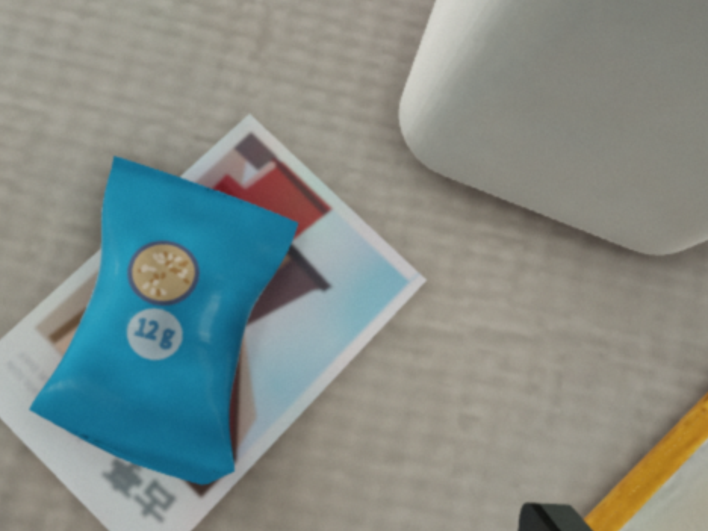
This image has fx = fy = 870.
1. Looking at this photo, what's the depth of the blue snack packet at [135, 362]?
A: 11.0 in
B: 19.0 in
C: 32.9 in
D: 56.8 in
A: 11.0 in
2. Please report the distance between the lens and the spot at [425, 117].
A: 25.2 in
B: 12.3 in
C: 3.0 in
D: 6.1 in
B: 12.3 in
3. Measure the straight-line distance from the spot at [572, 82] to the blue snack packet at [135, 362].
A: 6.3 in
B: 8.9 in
A: 6.3 in
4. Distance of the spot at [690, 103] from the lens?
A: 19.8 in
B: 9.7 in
B: 9.7 in
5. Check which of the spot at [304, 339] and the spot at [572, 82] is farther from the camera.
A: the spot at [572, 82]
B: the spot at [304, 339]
B: the spot at [304, 339]
